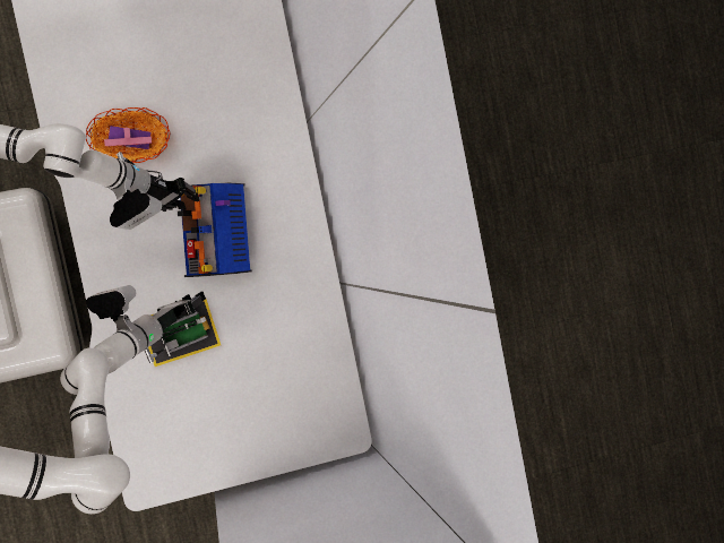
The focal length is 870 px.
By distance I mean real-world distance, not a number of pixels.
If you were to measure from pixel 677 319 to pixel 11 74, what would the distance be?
7.606 ft

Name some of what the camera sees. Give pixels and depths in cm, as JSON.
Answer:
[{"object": "orange basket", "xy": [151, 127], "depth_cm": 194.4}, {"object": "blue box", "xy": [230, 192], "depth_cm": 188.5}]

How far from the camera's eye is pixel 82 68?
1919 millimetres

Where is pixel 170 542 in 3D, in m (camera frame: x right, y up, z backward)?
(-0.596, -0.843, -2.701)

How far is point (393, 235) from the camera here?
4.844 feet

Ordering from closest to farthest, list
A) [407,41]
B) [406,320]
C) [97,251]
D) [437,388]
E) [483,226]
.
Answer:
1. [407,41]
2. [437,388]
3. [406,320]
4. [97,251]
5. [483,226]

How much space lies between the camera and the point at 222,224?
1.855 meters

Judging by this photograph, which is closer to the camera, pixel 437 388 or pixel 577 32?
pixel 437 388

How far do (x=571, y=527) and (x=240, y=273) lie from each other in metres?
1.674

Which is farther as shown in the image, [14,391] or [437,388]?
[14,391]

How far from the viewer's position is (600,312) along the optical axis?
2.968m

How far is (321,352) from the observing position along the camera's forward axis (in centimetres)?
203.4

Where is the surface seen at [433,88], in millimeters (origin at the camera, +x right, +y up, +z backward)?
(91, 231, -1093)

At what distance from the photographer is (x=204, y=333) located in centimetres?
196.8

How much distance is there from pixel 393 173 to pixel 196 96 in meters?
0.758

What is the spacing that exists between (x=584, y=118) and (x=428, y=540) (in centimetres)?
188.3

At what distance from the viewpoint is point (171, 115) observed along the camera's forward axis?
6.423ft

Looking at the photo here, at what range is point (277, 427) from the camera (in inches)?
79.39
